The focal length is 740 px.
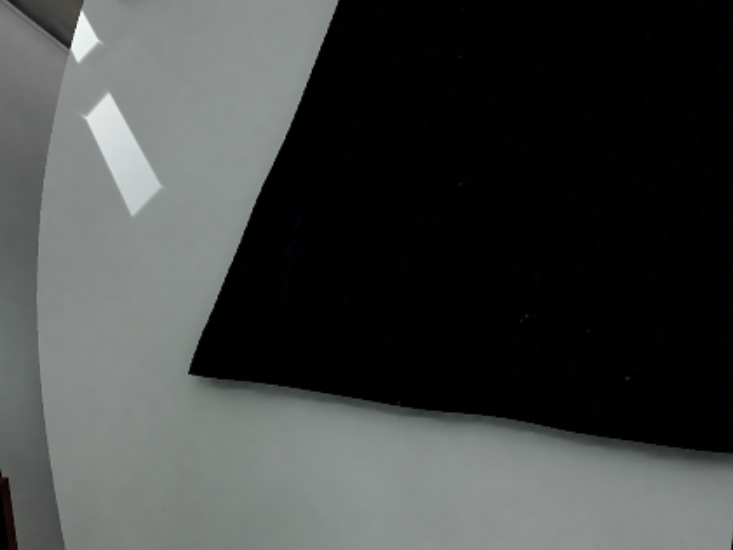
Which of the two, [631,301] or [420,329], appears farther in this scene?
[420,329]

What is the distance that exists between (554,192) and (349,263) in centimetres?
9.6

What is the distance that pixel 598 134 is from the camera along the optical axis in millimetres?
281

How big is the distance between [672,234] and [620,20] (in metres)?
0.108

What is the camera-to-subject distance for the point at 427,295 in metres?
0.293

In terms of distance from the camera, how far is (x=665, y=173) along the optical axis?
0.257 m

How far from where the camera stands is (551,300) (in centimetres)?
26.0

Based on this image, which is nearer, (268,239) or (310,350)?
(310,350)

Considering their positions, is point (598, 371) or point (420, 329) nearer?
point (598, 371)

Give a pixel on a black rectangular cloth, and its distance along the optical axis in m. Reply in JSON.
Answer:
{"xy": [568, 261], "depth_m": 0.263}

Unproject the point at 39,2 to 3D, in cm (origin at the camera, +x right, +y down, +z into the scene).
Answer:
(-55.5, -46.2, 128.0)

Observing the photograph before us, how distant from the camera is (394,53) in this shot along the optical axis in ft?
1.251

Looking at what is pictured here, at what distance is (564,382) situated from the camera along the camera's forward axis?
24.1cm

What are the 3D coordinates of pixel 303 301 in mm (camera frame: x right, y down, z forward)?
(-28, 12, 332)

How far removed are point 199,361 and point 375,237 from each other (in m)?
0.103

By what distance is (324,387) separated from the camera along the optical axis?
0.298 m

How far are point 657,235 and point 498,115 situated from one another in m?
0.097

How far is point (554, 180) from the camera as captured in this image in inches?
11.15
